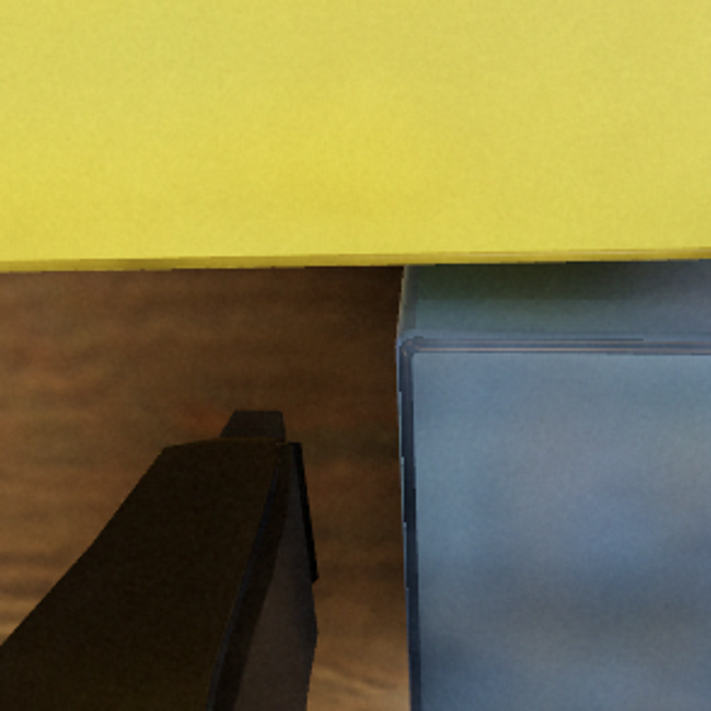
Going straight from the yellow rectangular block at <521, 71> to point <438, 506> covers 3 cm.
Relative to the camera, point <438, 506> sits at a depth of 7 cm.
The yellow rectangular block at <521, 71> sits 5 cm from the camera.
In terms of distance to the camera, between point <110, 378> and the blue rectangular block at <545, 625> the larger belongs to point <110, 378>.
